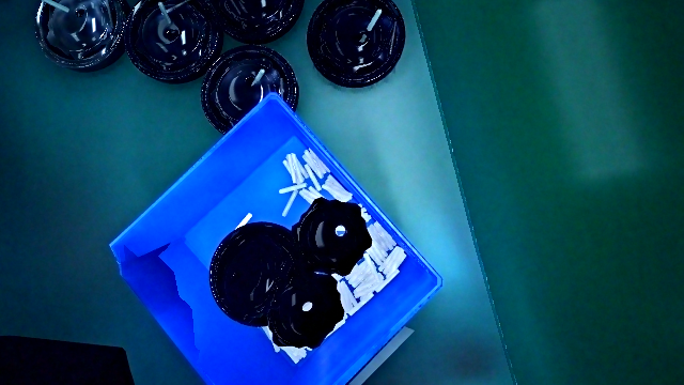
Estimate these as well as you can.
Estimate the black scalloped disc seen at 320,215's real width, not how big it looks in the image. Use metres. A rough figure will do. About 0.05 metres.
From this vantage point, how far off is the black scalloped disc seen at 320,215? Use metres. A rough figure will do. It's 0.19 metres away.
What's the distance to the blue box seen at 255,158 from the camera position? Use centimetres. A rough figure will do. It's 20 centimetres away.
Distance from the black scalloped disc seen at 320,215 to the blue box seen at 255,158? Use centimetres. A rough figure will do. Approximately 5 centimetres.
